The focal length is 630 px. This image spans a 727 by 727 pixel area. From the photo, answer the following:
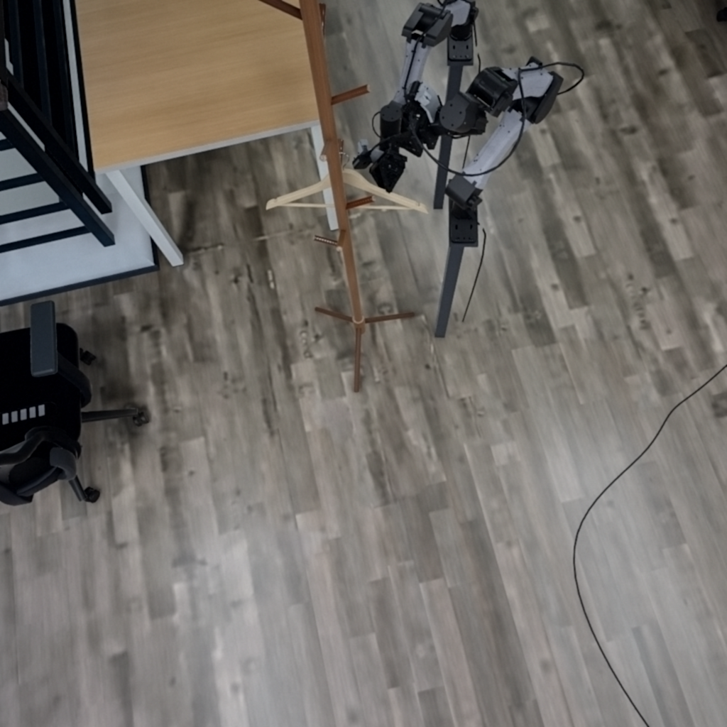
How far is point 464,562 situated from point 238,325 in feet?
4.39

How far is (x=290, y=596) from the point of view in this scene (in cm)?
234.6

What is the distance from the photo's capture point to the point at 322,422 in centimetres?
254.8

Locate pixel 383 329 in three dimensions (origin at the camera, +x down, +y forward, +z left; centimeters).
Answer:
(-14.3, 266.1, -8.6)

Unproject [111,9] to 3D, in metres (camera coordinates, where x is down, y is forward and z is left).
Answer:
(-1.296, 2.296, 0.924)

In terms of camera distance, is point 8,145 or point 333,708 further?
point 333,708

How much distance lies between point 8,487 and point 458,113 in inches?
70.73

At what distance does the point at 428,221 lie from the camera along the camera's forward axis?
2.81m

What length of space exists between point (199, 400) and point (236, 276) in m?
0.57

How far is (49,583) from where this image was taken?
240.0 cm

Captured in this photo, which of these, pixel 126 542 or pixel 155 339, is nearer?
pixel 126 542

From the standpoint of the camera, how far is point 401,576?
2350 mm

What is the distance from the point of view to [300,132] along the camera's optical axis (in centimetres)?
299.3

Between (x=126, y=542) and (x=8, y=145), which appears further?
(x=126, y=542)

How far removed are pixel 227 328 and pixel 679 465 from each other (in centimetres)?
191.0

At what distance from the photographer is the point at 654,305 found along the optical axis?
2.64 metres

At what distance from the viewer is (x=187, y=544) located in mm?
2422
